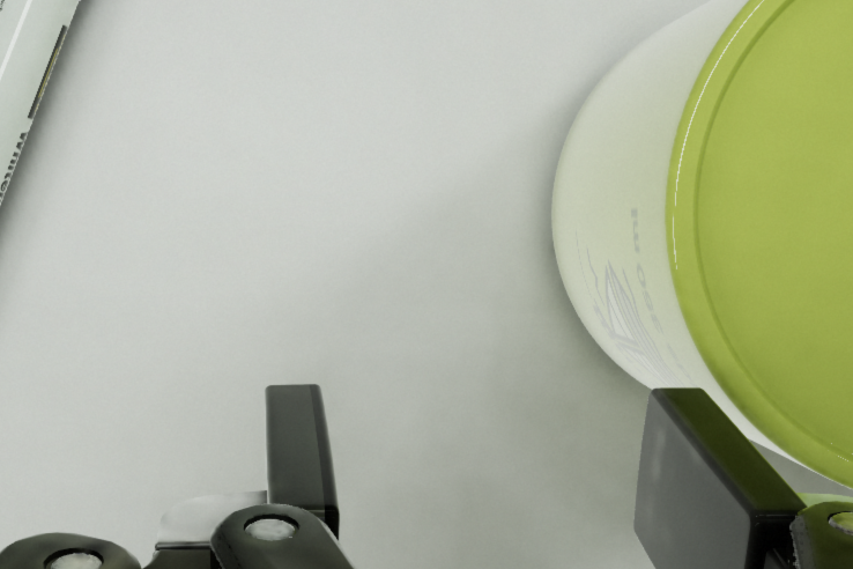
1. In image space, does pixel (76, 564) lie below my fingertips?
Yes.
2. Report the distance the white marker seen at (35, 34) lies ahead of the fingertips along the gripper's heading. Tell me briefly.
108 millimetres forward.
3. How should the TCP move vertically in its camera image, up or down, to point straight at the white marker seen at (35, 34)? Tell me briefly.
Up.
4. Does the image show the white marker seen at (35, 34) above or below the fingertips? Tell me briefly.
In the image, the white marker seen at (35, 34) is above the fingertips.
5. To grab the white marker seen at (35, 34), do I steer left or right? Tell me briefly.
Left, that's it.
